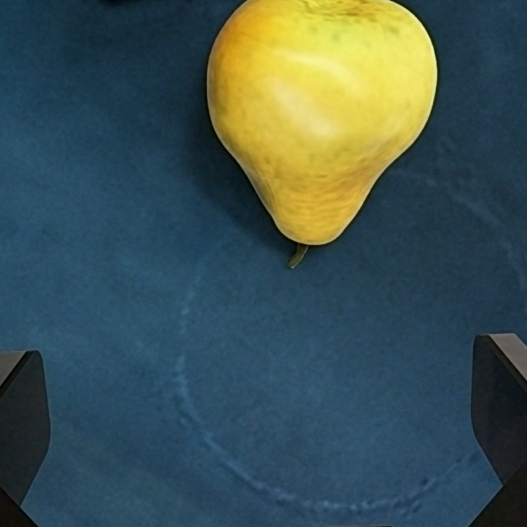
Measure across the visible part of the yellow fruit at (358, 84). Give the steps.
True size: about 7.1 cm
Opposite edges: (231, 154), (432, 45)
Apparent size = sqrt((432 - 231)^2 + (154 - 45)^2) = 229 px
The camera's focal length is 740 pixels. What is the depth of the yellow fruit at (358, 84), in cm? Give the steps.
Depth = focal length * true size / apparent size = 740 * 7.1 / 229 = 22.9 cm
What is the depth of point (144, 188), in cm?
29.0
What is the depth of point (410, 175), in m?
0.30
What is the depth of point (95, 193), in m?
0.29
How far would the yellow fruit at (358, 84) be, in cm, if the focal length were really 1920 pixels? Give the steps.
Depth = focal length * true size / apparent size = 1920 * 7.1 / 229 = 59.5 cm
